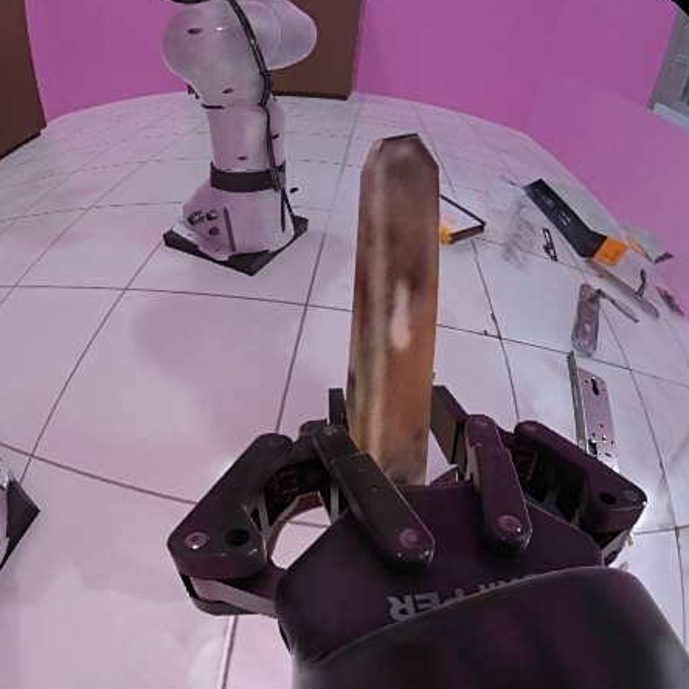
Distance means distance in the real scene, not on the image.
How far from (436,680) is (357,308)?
0.389 feet

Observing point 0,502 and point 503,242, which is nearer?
point 0,502

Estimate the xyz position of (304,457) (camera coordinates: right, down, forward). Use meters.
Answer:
(-0.013, 0.037, 0.114)

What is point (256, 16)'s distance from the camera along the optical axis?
29.1 centimetres

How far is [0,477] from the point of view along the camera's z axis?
0.823ft

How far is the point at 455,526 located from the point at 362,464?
0.100 ft

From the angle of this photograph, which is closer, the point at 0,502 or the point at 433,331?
the point at 433,331

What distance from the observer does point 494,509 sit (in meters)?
0.07

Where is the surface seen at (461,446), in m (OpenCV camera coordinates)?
(0.046, 0.038, 0.130)

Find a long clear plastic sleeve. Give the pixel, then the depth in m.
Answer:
(517, 245), 0.726 m

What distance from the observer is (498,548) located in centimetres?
6.6

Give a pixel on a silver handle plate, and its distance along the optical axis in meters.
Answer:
(588,335), 0.551 meters

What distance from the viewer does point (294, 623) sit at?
0.05m

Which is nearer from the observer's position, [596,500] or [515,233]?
[596,500]

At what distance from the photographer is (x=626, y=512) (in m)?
0.07

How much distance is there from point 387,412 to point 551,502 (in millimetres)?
76

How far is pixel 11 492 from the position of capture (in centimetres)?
24.7

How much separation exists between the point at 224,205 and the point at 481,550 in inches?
20.88

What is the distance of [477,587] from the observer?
0.06m
